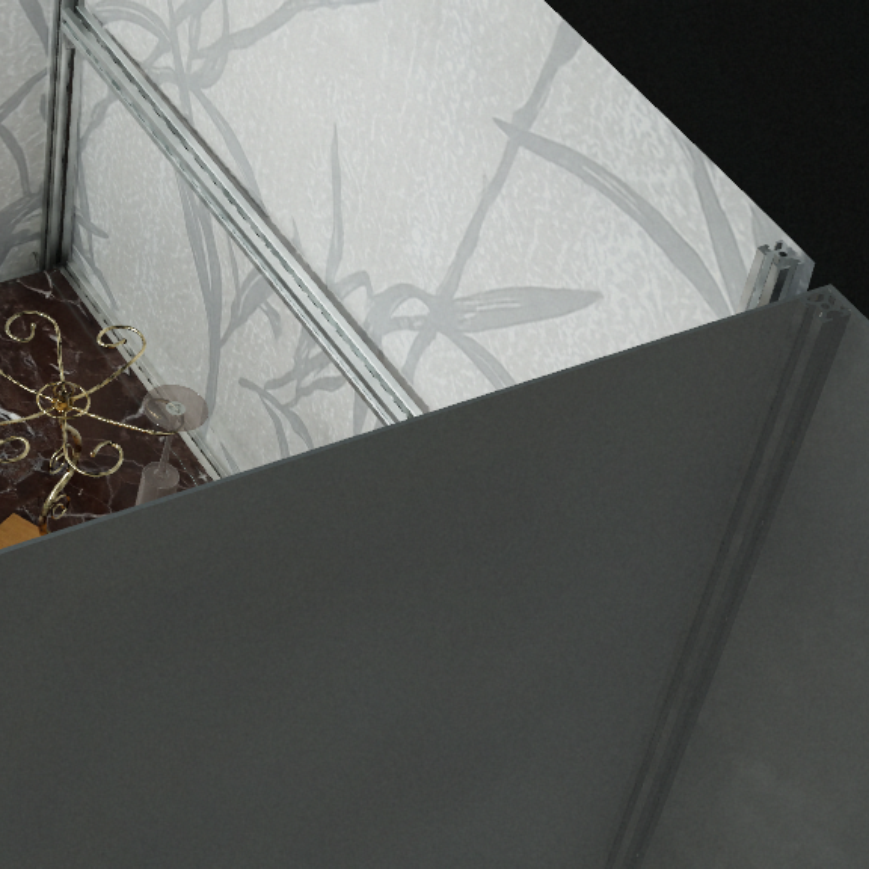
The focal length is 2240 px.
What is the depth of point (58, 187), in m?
2.991
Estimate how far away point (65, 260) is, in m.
3.091
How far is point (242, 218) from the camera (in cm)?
254.0
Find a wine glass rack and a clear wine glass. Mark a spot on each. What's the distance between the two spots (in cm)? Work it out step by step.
Wine glass rack: at (8, 531), depth ≈ 265.6 cm
Clear wine glass: at (162, 402), depth ≈ 239.7 cm
Difference in the image plane ≈ 25.2 cm
Depth difference = 265.6 - 239.7 = 25.9 cm
Distance = √(difference in the image plane² + depth difference²) = √(25.2² + 25.9²) = 36.1 cm
